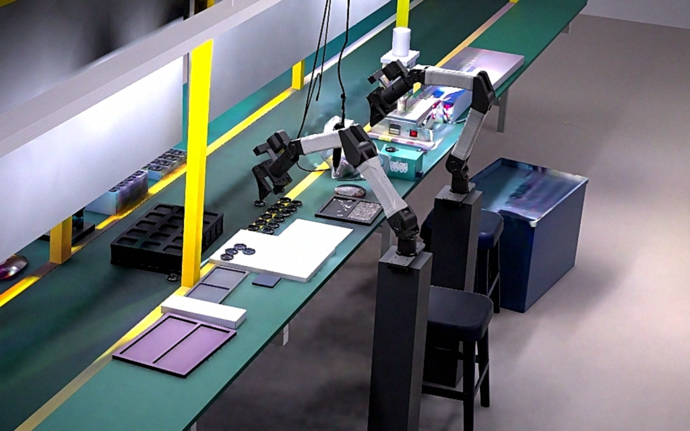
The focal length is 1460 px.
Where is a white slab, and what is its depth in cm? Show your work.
Position in the image: (293, 254)
Edges: (223, 245), (322, 265)
Span in pixels = sqrt((322 - 223)^2 + (265 - 245)^2) = 101 px
True span: about 33.9 cm
Distance from the camera = focal length * true span / span in pixels = 1460 * 33.9 / 101 = 490.0 cm
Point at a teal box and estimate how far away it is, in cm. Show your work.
Position in the image: (408, 161)
Edges: (399, 179), (404, 149)
Span in pixels = sqrt((404 - 399)^2 + (179 - 149)^2) = 30 px
True span: about 11.9 cm
Distance from the camera = focal length * true span / span in pixels = 1460 * 11.9 / 30 = 579.1 cm
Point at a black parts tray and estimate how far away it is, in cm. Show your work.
Position in the image: (325, 210)
Edges: (322, 205), (379, 214)
Span in pixels = sqrt((379 - 322)^2 + (214 - 205)^2) = 58 px
True span: about 20.4 cm
Distance from the camera = focal length * true span / span in pixels = 1460 * 20.4 / 58 = 513.5 cm
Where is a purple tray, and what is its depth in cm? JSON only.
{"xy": [160, 343], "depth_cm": 410.4}
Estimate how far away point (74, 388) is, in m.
3.85
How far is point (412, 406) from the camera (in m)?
4.90
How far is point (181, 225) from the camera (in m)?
4.71
